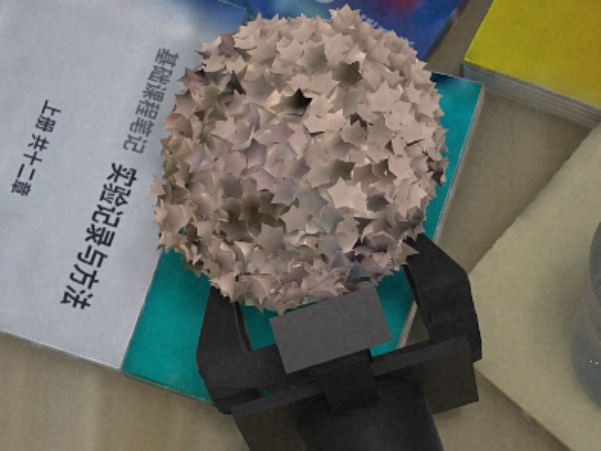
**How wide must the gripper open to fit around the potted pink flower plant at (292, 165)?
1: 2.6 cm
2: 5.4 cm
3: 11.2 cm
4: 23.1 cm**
3

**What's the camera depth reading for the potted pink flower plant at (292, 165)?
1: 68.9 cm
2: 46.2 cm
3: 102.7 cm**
1

